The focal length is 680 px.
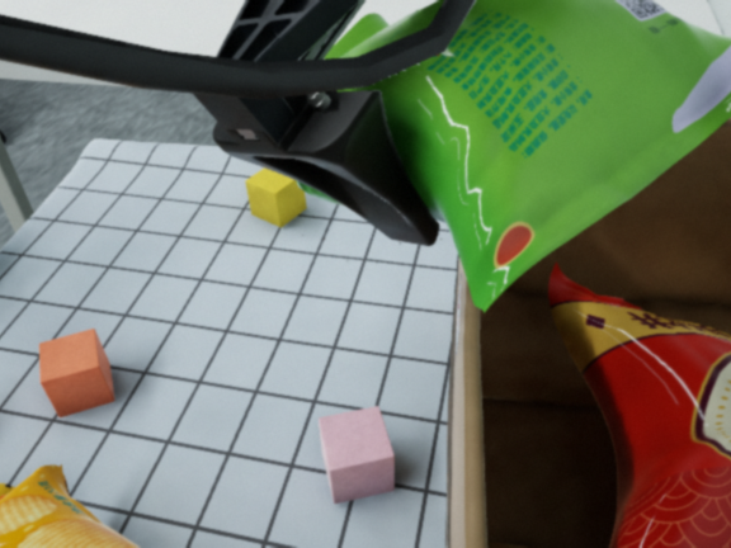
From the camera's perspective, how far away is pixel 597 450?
391 millimetres

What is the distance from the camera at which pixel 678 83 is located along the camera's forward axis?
19.3cm

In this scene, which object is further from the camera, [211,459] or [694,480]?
[211,459]

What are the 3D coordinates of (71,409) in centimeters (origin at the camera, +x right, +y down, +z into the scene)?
(-18.5, 8.5, 42.5)

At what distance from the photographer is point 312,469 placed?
1.287 ft

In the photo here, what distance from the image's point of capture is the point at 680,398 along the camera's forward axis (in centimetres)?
30.4

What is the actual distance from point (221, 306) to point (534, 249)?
36.3cm

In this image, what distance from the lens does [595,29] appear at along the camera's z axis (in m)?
0.192

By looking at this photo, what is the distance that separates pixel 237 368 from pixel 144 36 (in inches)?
17.58

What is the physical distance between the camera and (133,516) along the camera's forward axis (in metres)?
0.374

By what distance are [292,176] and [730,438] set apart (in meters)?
0.207

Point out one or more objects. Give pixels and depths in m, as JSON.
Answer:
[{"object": "orange cube", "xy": [70, 376], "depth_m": 0.408}, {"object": "light pink cube", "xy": [362, 457], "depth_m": 0.358}]

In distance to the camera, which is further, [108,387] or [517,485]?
[108,387]

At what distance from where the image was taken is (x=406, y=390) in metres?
0.434

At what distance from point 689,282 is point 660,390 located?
7.17 inches

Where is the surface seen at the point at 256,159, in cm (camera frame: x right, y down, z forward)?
(-3.2, -3.4, 19.9)

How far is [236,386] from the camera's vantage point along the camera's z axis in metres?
0.442

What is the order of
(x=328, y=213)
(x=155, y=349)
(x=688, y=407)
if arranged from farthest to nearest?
(x=328, y=213) → (x=155, y=349) → (x=688, y=407)
